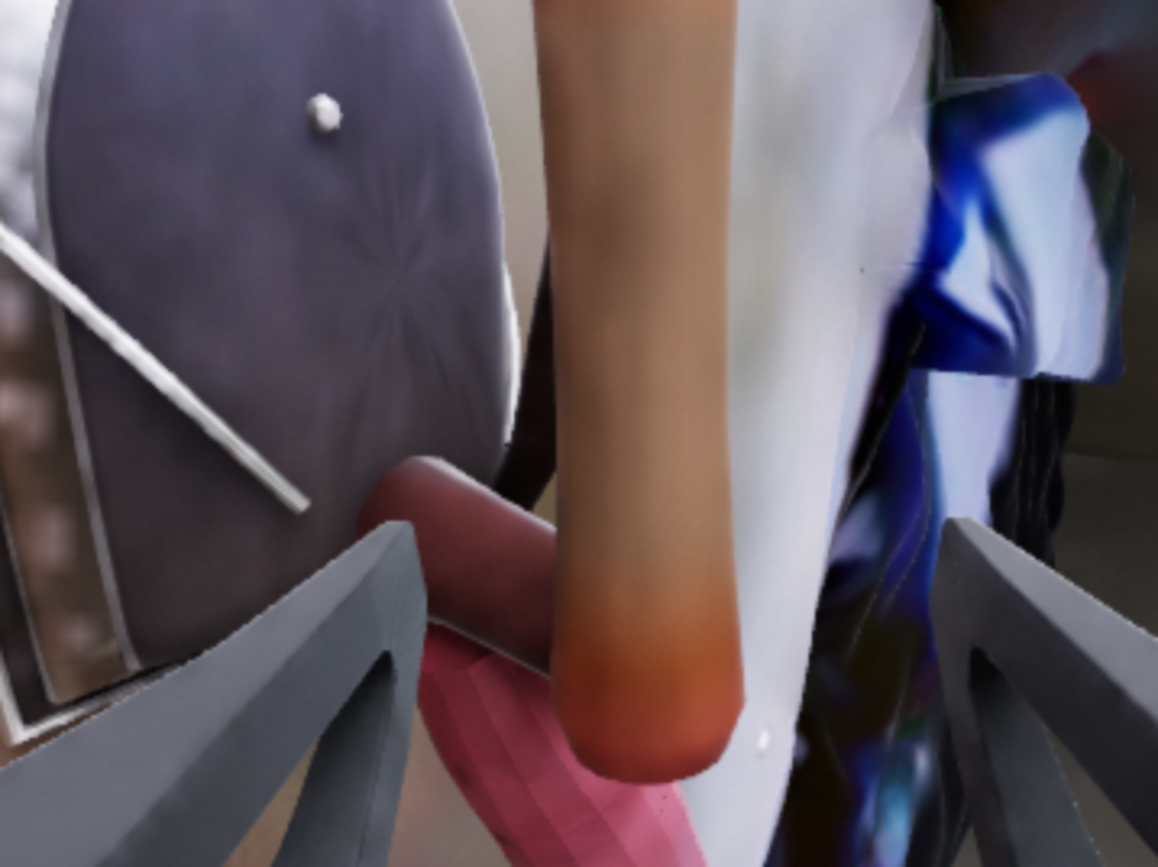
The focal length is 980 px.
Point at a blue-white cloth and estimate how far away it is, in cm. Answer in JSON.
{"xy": [1026, 182], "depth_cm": 68.8}
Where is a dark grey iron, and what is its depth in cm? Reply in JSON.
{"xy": [66, 72], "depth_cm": 17.7}
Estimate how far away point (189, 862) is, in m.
0.063
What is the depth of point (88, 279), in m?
0.180
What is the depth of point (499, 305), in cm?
24.6
